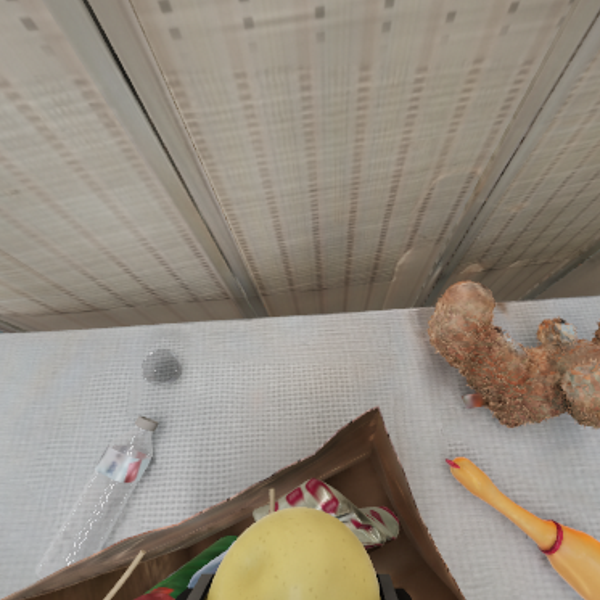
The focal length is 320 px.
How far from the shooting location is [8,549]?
439 mm

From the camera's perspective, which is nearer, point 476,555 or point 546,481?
point 476,555

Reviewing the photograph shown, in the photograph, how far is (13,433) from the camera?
51.1 cm

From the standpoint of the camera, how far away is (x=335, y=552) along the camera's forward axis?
0.114m

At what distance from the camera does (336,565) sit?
11.0cm

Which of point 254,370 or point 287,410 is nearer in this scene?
point 287,410

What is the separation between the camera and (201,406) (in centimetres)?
50.1

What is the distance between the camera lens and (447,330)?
1.237ft

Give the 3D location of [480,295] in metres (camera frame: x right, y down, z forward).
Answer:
(0.210, 0.000, 0.356)

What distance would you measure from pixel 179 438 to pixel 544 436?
0.547m

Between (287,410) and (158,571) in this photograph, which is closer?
(158,571)

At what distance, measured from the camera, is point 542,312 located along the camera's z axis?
51.4 centimetres

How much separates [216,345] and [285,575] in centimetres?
45.9

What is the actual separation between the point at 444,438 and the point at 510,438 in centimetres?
9.7

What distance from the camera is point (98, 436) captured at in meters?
0.496

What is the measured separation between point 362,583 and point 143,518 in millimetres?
456

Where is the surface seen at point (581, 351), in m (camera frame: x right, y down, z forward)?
(0.371, 0.073, 0.387)
